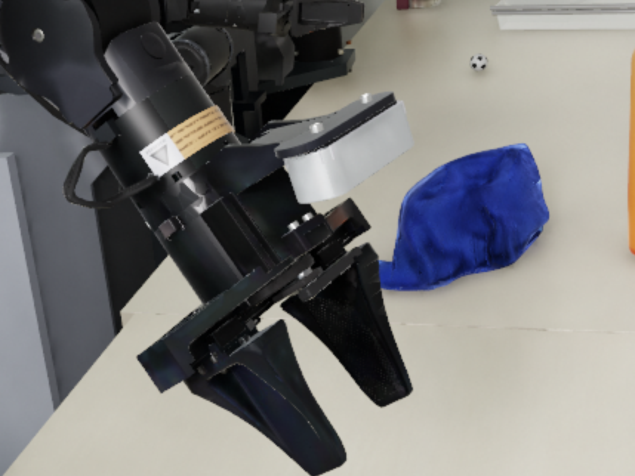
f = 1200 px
The span of the blue cloth from edge to edge is 0.5ft.
From the viewpoint of this photo, the blue cloth is 3.8ft away.
Taking depth into account, the blue cloth at (496, 187) and the long white box at (536, 9) are 2.8ft apart.
The distance from the camera to the long white box at (536, 9) is 6.2ft.
